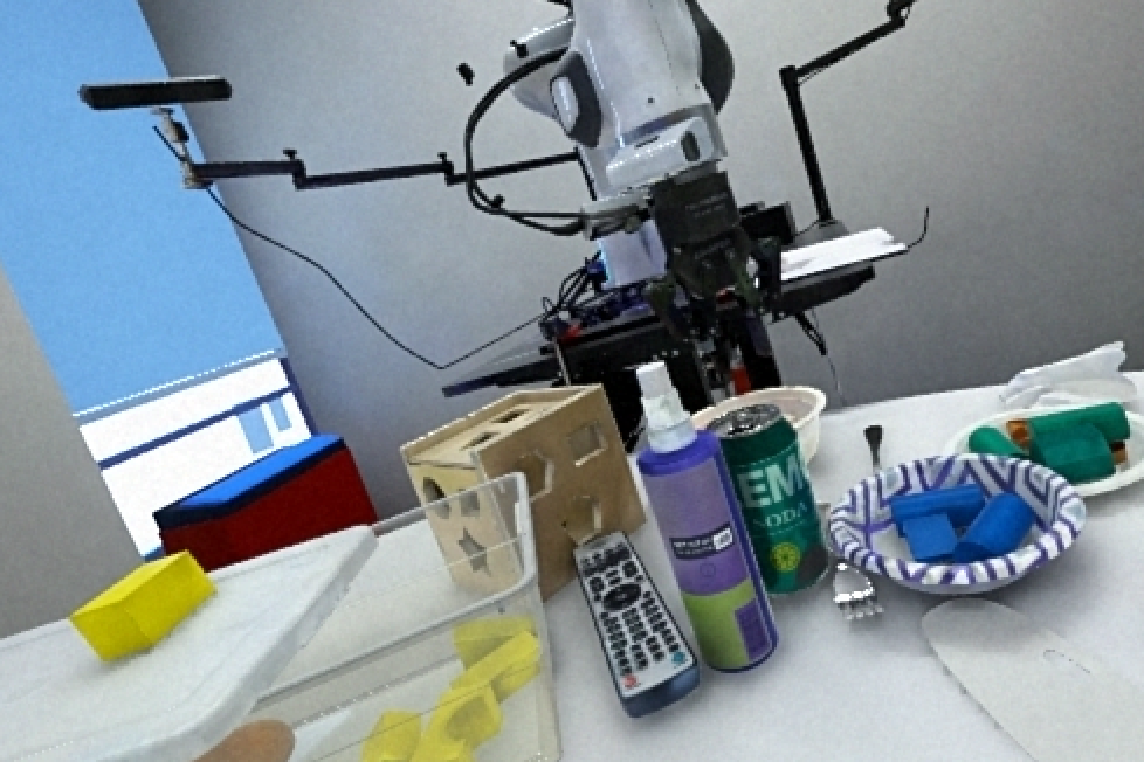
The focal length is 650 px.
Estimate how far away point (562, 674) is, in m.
0.439
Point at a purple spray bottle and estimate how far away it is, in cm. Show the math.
Position in the image: (679, 503)
Edge pixels: (676, 449), (750, 670)
Apparent span = √((750 − 676)² + (670 − 449)²) = 233 px
Real span ≈ 14.1 cm
Depth = focal length × real span ÷ apparent span = 650 × 14.1 ÷ 233 = 39.3 cm
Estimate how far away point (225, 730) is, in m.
0.278
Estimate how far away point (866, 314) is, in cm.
219.9
